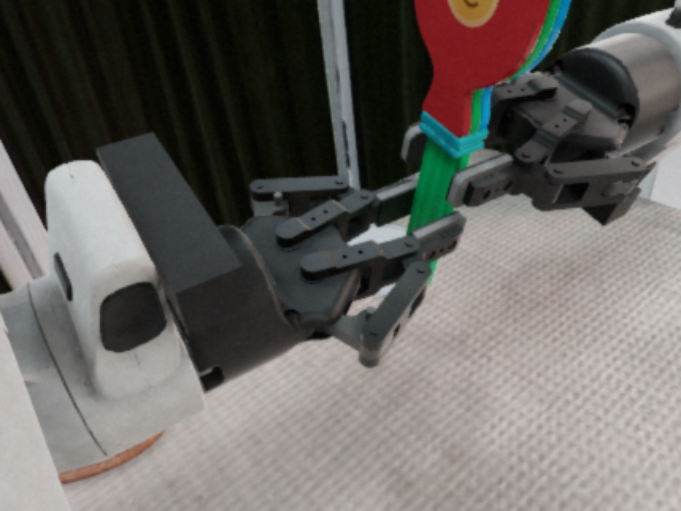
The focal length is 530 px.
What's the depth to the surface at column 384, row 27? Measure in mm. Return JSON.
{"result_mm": 805}
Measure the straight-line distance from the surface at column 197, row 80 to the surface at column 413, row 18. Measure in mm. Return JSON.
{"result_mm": 338}
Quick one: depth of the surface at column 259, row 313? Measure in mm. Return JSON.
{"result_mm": 243}
